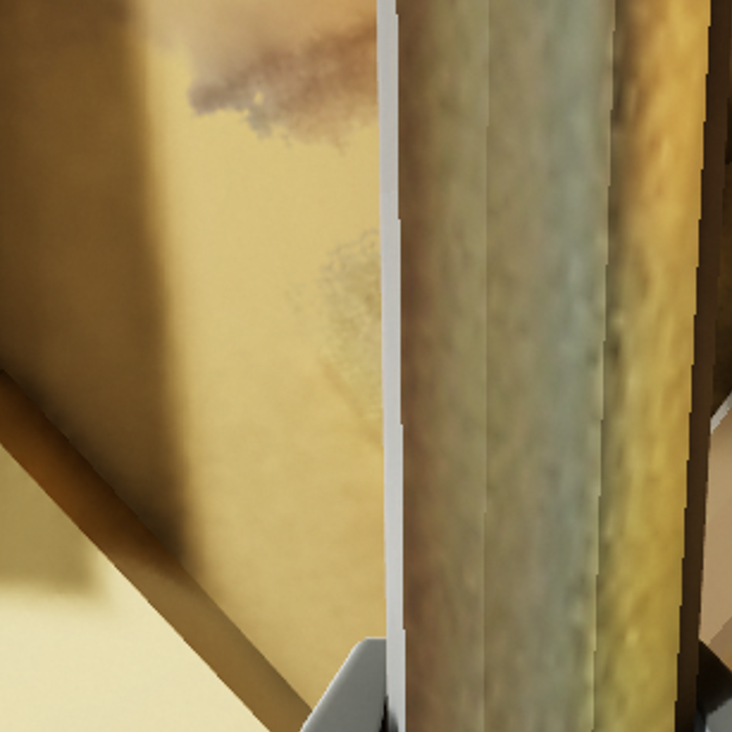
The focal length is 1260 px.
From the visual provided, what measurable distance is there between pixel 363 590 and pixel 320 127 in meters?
0.087

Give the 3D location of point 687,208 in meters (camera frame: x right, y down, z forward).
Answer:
(0.021, -0.010, 0.079)

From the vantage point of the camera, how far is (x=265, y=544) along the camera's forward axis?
228 millimetres

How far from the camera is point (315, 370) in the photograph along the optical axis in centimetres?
21.1

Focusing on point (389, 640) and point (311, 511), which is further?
point (311, 511)

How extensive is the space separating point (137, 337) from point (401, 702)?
128mm

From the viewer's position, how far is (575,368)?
0.079 m

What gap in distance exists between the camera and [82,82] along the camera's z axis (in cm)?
19.2

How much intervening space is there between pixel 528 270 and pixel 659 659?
3.0 centimetres

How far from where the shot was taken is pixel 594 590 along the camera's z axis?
0.083 meters

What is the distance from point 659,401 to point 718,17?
25mm

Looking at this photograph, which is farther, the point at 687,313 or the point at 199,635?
the point at 199,635

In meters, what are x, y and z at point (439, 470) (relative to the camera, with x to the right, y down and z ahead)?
(0.005, 0.007, 0.085)

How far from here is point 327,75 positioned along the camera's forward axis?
18.8cm

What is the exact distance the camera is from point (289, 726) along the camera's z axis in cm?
23.5

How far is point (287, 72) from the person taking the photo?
18.8 centimetres

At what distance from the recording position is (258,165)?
0.195 meters

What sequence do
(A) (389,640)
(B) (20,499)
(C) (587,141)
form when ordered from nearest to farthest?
(C) (587,141) → (A) (389,640) → (B) (20,499)

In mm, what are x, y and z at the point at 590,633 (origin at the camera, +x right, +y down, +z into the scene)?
(15, 18, 84)

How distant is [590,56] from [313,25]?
11.7cm

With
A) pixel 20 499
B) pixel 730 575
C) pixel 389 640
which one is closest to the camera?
pixel 389 640

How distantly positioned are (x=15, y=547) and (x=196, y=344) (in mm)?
45

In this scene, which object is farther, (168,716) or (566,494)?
(168,716)
